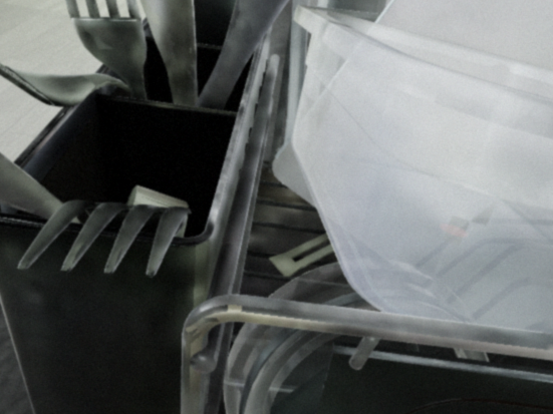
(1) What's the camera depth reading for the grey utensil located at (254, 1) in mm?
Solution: 165 mm
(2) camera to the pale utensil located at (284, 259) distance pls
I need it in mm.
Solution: 290 mm
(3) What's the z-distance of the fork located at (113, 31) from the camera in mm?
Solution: 185 mm
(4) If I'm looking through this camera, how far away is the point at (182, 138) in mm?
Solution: 223 mm
